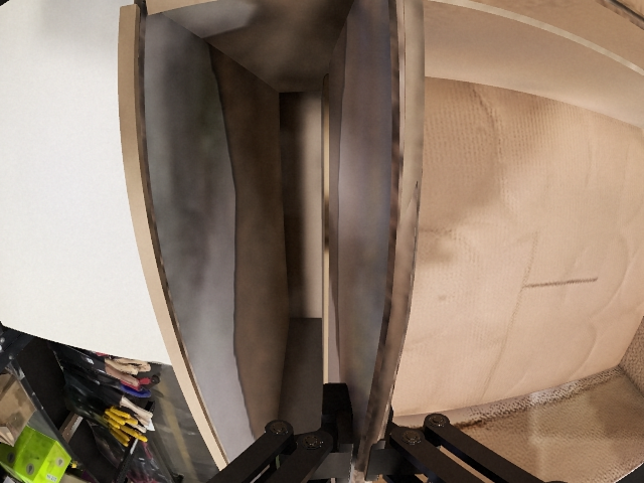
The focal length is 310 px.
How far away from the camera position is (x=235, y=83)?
0.135 m

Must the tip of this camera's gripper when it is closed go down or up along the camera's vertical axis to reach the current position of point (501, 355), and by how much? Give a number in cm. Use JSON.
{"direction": "down", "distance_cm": 3.9}

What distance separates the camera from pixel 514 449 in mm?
185

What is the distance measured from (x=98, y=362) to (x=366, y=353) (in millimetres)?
1394

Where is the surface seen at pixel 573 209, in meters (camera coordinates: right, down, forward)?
(0.173, -0.022, 0.168)

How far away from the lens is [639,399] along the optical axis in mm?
183

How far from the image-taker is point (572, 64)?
7.4 centimetres

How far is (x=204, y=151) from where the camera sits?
10.2cm

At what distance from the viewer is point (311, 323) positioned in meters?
0.380

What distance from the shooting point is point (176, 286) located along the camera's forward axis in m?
0.081

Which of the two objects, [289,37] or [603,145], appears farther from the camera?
[603,145]

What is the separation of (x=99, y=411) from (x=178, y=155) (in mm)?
1650

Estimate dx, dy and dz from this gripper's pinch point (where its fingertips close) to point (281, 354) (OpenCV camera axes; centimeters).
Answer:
(-5.0, 6.0, 19.3)

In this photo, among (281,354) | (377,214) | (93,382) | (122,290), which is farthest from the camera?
(93,382)

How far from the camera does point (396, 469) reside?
0.068 meters

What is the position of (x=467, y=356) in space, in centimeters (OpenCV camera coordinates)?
(11.1, 8.8, 21.2)

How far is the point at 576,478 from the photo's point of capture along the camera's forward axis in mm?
141

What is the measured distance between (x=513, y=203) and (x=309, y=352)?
25.3 cm

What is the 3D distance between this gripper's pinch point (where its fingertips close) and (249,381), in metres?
0.078

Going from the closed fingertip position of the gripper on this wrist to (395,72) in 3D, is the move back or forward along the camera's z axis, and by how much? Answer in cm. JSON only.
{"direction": "back", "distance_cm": 6.4}

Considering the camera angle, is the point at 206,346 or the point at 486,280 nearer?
the point at 206,346

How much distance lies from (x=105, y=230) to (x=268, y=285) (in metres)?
0.274

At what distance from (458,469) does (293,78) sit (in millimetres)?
231

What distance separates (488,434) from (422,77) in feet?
0.915

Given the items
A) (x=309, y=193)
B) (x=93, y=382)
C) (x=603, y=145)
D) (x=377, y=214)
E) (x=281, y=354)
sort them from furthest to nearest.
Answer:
(x=93, y=382) > (x=309, y=193) > (x=281, y=354) > (x=603, y=145) > (x=377, y=214)

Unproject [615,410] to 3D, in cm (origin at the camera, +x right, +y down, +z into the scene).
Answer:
(29.9, 17.2, 18.7)

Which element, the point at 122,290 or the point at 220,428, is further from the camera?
the point at 122,290
